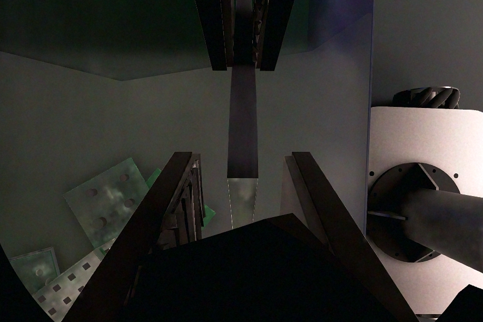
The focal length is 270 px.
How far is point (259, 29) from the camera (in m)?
0.093
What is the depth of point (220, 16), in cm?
8.6
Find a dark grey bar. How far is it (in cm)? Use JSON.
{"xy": [247, 156], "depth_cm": 10.3}
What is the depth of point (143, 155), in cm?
21.0
